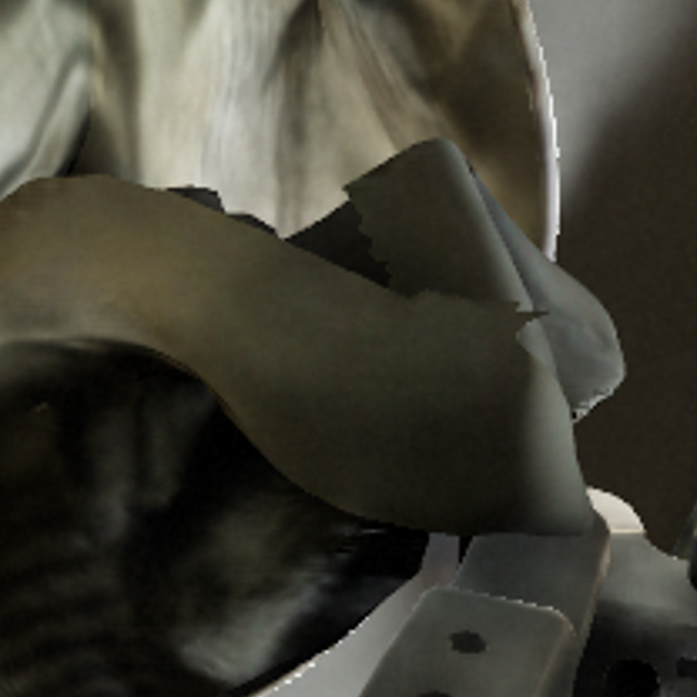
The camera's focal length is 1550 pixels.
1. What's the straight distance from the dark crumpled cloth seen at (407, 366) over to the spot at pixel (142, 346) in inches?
1.4 in
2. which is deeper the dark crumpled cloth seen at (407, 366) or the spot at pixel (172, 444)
the spot at pixel (172, 444)
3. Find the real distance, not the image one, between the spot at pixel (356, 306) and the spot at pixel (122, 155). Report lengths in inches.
12.9 in
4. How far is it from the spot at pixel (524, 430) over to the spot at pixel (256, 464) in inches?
1.7 in
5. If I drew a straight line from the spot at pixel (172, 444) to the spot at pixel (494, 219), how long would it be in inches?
1.6 in
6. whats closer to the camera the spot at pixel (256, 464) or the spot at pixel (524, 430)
the spot at pixel (524, 430)
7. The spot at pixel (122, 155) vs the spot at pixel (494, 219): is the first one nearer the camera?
nope
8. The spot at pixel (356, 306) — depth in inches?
5.7 in
